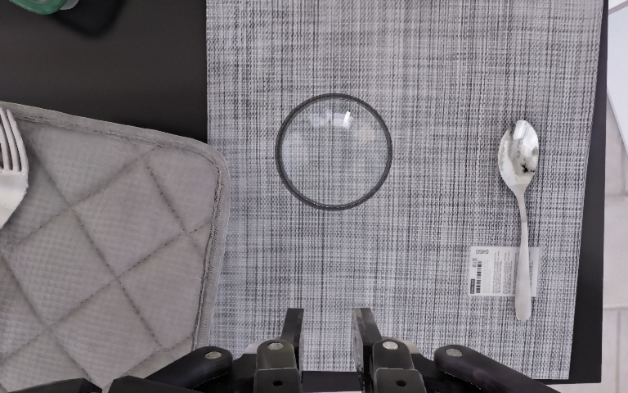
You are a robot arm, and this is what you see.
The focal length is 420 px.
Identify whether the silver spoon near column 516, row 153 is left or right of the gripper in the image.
Right, as far as I can tell.
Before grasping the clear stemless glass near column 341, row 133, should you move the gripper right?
Yes.
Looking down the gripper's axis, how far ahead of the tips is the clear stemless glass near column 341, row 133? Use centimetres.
Approximately 18.8 cm.
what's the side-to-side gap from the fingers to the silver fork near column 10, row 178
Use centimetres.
Should be 19.3 cm left.
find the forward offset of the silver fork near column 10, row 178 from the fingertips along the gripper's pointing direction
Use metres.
Something like 0.085 m.
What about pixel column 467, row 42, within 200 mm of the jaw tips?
No.
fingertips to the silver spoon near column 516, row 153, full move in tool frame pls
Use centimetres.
Go 16.7 cm right, 7.8 cm up and 18.7 cm forward.
